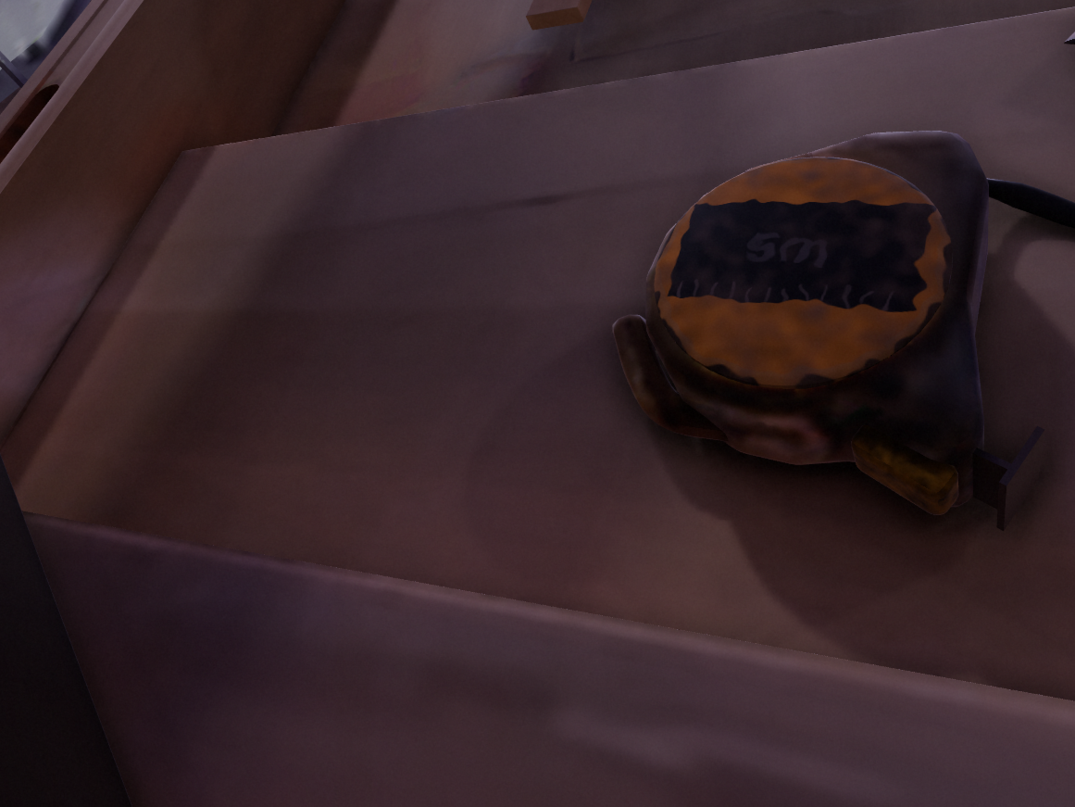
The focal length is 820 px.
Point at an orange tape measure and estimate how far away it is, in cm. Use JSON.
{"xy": [807, 318], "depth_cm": 13.0}
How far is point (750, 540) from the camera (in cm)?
14.3
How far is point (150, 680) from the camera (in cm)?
13.0
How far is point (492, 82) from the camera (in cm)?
31.4
